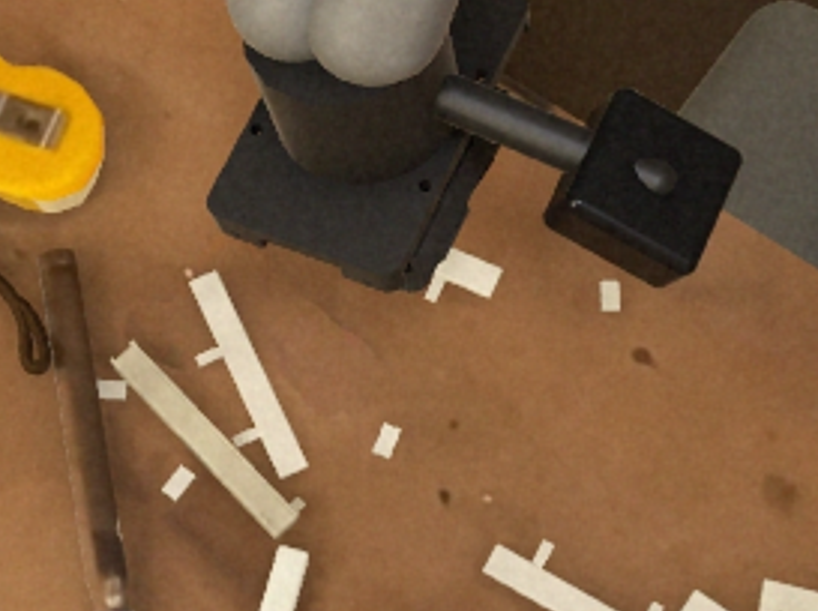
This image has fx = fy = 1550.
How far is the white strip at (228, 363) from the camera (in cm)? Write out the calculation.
Actual size: about 8.6 cm
Endpoints: (190, 281), (283, 479)
Size in pixels = sqrt((283 - 190)^2 + (479 - 281)^2) = 219 px
Distance = focal length * actual size / size in pixels = 1550 * 8.6 / 219 = 60.9 cm
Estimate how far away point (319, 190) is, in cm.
46.0
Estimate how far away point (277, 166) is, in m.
0.466
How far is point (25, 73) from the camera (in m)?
0.603
